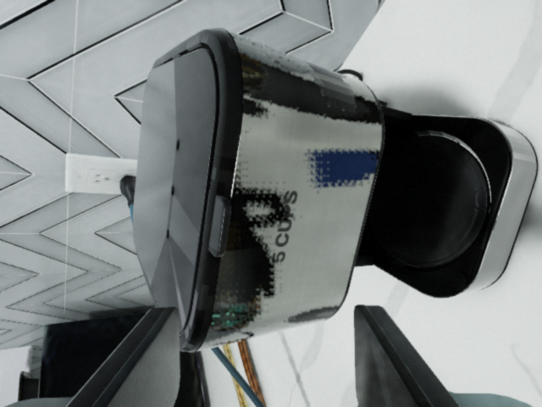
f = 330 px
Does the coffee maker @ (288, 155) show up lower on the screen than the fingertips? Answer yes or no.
No.
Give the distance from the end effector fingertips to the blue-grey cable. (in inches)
The blue-grey cable sits 14.9 inches from the gripper's fingertips.
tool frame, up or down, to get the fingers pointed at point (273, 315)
In the end effector's frame, the vertical direction toward point (273, 315) is down.
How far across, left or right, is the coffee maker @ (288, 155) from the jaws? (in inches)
The left/right gap between the gripper fingers and the coffee maker measures 0.3 inches to the right.
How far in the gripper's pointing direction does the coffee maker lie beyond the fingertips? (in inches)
In the gripper's forward direction, the gap from the tips to the coffee maker measures 2.1 inches.
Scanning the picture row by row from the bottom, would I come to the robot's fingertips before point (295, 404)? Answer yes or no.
No.
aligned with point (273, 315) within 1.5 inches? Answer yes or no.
yes
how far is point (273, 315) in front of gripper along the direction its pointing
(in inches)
Depth-wise, along the approach, point (273, 315) lies in front of the fingers by 2.6 inches.
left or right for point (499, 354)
Relative to the gripper, point (499, 354) is on the right.
